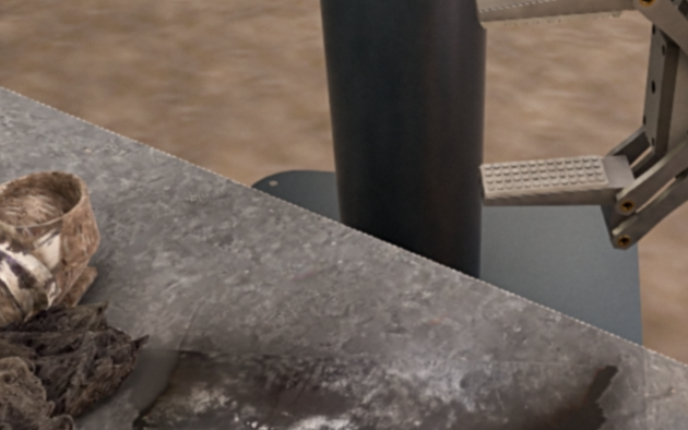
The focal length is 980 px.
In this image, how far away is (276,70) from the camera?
2107 mm

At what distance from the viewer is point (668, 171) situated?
15.99 inches

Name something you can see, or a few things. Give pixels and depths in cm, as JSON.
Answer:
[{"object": "rusty beige-brown fitting", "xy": [13, 272], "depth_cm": 70.0}]

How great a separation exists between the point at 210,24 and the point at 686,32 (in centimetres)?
200.7

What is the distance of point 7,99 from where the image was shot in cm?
103.2

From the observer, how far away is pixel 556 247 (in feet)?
3.99

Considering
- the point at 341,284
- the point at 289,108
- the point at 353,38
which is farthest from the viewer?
the point at 289,108

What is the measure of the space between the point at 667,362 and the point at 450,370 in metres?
0.16

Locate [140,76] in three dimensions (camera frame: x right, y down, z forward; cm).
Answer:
(-43.1, -29.3, 211.9)

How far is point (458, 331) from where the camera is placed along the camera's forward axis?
72.5 cm

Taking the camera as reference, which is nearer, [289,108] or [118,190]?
[118,190]

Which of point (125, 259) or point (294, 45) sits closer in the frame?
point (125, 259)

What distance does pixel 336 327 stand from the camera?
736 mm

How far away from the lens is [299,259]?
802 millimetres

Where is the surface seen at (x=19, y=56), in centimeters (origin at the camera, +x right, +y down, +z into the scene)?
(-71.4, -35.0, 222.2)

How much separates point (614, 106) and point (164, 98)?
2.995 feet

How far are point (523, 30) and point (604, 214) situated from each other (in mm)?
1811

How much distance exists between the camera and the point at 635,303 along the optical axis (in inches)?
44.38
